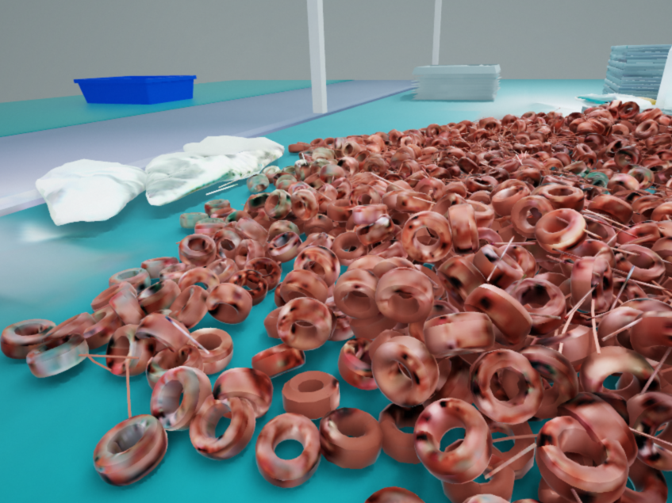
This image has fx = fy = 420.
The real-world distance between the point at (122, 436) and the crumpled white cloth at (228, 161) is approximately 0.396 m.
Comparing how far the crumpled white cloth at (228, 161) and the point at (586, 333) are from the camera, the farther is the crumpled white cloth at (228, 161).
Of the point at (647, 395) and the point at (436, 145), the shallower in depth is the point at (647, 395).
